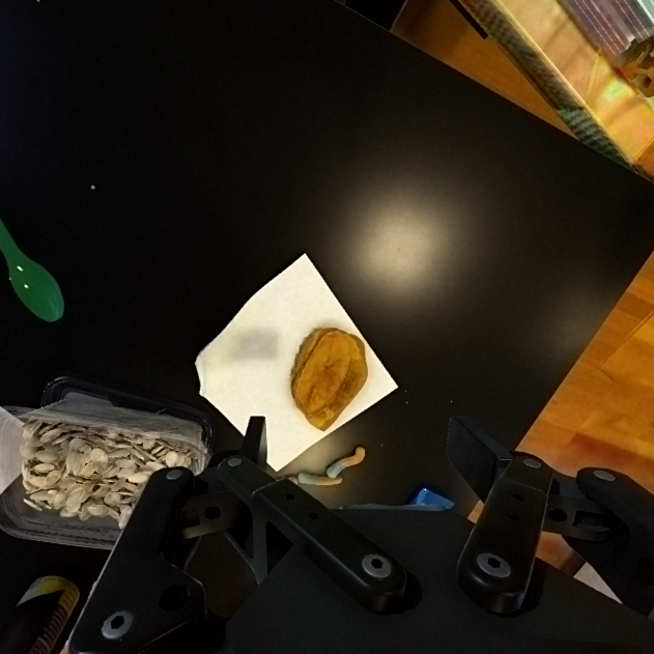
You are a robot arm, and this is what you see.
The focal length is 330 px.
* **distance from camera to the green plastic spoon at [40, 287] (millimeters):** 276
* **distance from camera to the spot at pixel [109, 154] (millimeters):** 273
* **distance from camera to the spot at pixel [134, 235] (millimeters):** 286
* **distance from camera to the spot at pixel [329, 95] (millimeters):** 298
* **distance from camera to the spot at pixel [144, 17] (millimeters):** 265
* **distance from camera to the spot at pixel [447, 5] (millimeters):** 1003
